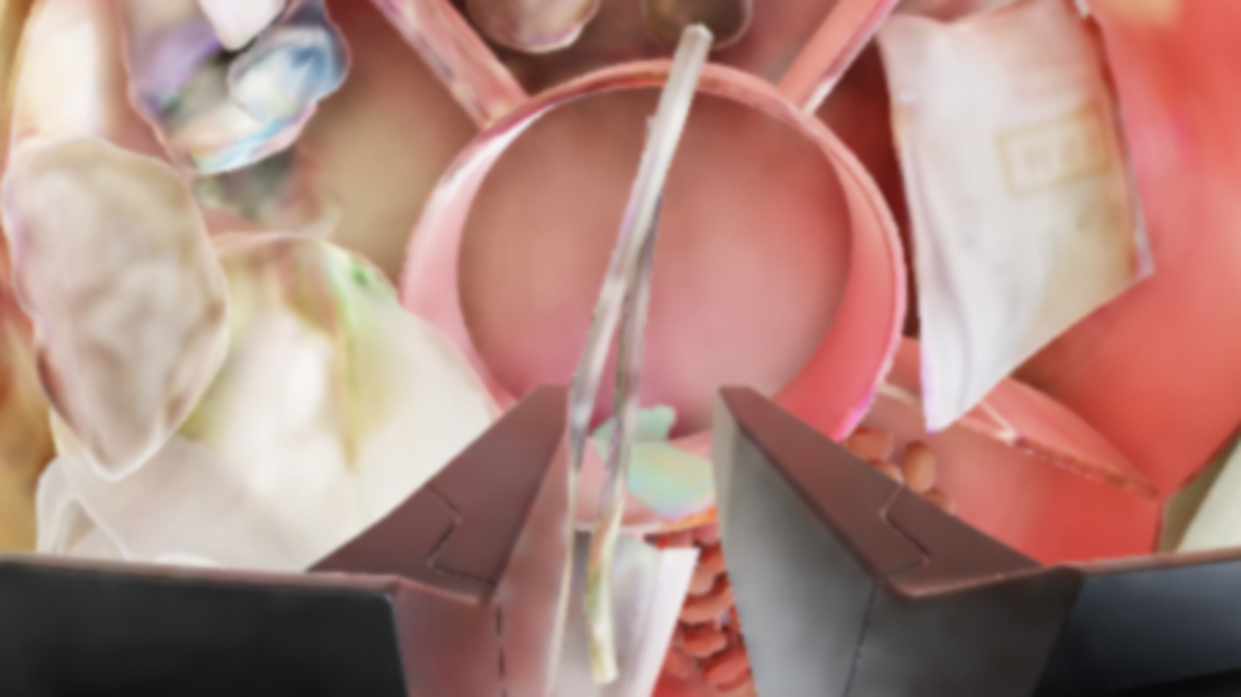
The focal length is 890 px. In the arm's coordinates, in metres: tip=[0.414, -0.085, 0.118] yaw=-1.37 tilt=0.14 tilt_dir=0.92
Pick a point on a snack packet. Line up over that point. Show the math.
Snack packet: pixel (1029, 233)
Going straight down, the gripper lands at: (651, 262)
Offset right in the picture: about 0.074 m
Offset up in the picture: about 0.018 m
Picture right, in the arm's axes = (cos(yaw), sin(yaw)) = (cos(-1.37), sin(-1.37)) = (0.199, -0.980)
Picture up, in the arm's axes = (-sin(yaw), cos(yaw)) = (0.980, 0.199)
Move = offset right * picture right + offset up * picture up = 0.074 * (0.199, -0.980) + 0.018 * (0.980, 0.199) = (0.032, -0.069) m
Goal = tip + move = (0.414, -0.085) + (0.032, -0.069) = (0.446, -0.154) m
Distance to move = sqrt(0.032^2 + (-0.069)^2) = 0.076 m
Lined up before the move (within 0.02 m)? 0.076 >= 0.02, so no
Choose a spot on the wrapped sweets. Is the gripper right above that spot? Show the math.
Wrapped sweets: pixel (261, 84)
Going straight down, the gripper lands at: (651, 262)
Offset right in the picture: about -0.070 m
Offset up in the picture: about 0.044 m
Picture right, in the arm's axes = (cos(yaw), sin(yaw)) = (cos(-1.37), sin(-1.37)) = (0.199, -0.980)
Picture up, in the arm's axes = (-sin(yaw), cos(yaw)) = (0.980, 0.199)
Move = offset right * picture right + offset up * picture up = -0.070 * (0.199, -0.980) + 0.044 * (0.980, 0.199) = (0.029, 0.077) m
Goal = tip + move = (0.414, -0.085) + (0.029, 0.077) = (0.443, -0.008) m
Distance to move = sqrt(0.029^2 + 0.077^2) = 0.082 m
Lined up (within 0.02 m)? 0.082 >= 0.02, so no
